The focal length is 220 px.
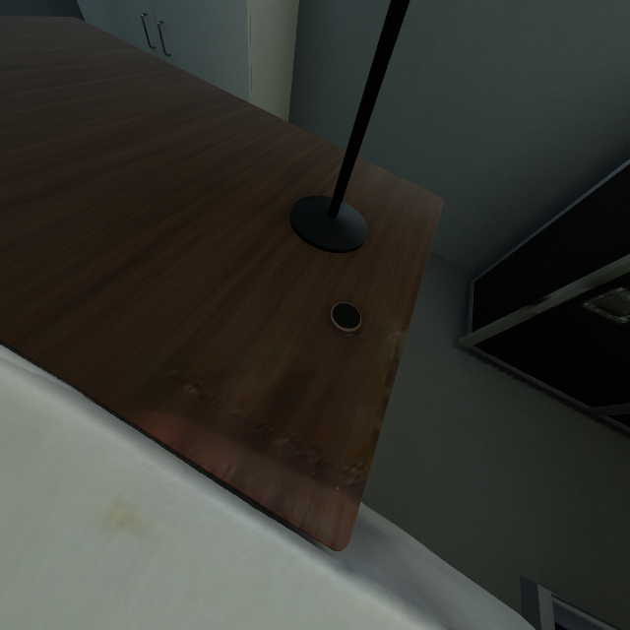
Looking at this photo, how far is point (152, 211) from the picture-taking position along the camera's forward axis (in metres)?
0.34

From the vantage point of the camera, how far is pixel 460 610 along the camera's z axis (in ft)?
0.79

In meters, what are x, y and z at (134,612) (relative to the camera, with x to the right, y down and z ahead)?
(-0.112, 0.184, 0.136)

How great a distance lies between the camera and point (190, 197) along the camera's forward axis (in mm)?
370

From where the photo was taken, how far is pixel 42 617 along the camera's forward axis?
0.421 feet

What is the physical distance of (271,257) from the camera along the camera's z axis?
0.34 m

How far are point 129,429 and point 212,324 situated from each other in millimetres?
122

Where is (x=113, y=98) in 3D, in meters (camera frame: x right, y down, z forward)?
(-0.432, -0.464, 0.471)

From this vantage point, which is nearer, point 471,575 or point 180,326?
point 180,326

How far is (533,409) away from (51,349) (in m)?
1.77

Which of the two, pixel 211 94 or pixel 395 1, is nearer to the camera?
pixel 395 1

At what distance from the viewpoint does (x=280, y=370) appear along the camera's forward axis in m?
0.26

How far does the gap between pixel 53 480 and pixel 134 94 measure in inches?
29.11

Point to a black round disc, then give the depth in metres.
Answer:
[350, 316], 0.309 metres

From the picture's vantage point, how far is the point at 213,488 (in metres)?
0.17

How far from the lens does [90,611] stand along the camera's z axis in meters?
0.13

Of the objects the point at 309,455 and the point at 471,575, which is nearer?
the point at 309,455

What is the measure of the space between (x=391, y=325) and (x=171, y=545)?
0.31 m
